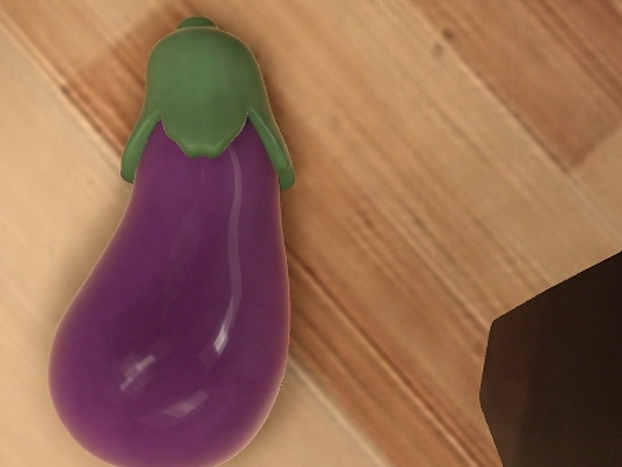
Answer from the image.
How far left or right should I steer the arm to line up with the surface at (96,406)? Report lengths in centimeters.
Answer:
Close to 2.0 cm to the left.
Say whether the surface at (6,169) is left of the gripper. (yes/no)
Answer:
yes
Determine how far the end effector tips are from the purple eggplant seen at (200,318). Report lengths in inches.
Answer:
My estimate: 1.2 in.
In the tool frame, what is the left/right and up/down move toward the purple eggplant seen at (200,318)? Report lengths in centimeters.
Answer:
It's 0.3 cm to the left and 1.3 cm down in the gripper's frame.
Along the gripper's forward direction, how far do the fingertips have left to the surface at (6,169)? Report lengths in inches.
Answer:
2.3 in along the approach axis.
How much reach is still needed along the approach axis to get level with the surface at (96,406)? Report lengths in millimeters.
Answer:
22 mm along the approach axis.
